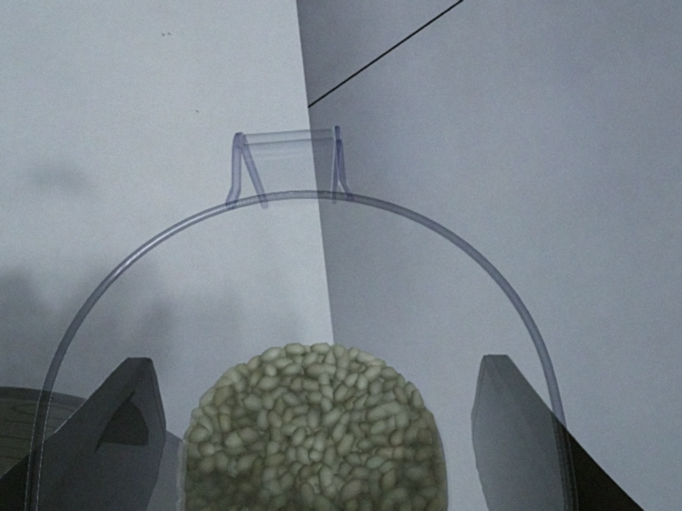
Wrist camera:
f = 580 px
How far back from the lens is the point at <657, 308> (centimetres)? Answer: Somewhere near 31.8cm.
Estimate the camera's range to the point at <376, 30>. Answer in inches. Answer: Around 21.0in.
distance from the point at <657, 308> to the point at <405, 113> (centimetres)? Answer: I'd say 25.1cm.
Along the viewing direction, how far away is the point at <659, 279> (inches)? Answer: 12.6in.
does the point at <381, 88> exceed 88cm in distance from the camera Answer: No.
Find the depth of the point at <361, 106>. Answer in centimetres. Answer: Maybe 51.9cm.
